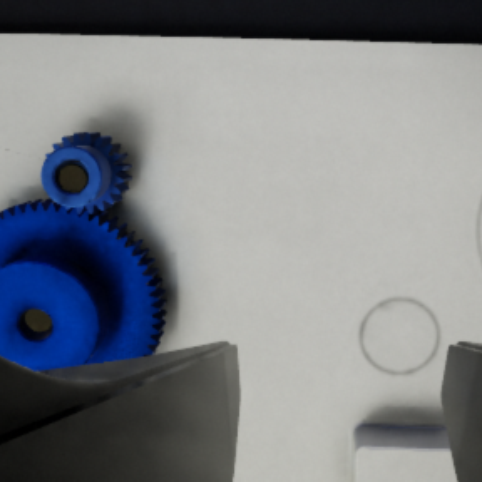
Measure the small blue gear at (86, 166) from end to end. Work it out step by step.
Actual size ~ 2.1 cm
Opposite edges: (86, 132), (86, 210)
Apparent size = 210 - 132 = 78 px
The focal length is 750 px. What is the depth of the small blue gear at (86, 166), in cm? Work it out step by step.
Distance = focal length * actual size / apparent size = 750 * 2.1 / 78 = 20.2 cm
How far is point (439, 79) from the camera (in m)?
0.205
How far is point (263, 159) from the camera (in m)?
0.210
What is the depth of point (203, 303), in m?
0.218
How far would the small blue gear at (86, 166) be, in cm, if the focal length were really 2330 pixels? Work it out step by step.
Distance = focal length * actual size / apparent size = 2330 * 2.1 / 78 = 62.7 cm
